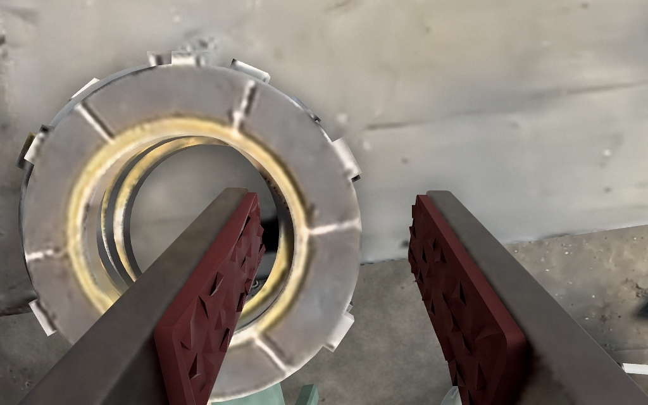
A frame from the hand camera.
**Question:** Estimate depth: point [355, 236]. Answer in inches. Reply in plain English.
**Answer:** 3.4 inches or so.

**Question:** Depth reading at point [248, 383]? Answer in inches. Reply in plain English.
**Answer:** Close to 3.6 inches.

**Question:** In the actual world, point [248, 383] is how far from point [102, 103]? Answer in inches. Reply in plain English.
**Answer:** Straight line: 3.5 inches.

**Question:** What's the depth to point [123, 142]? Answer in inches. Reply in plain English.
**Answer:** 3.4 inches.

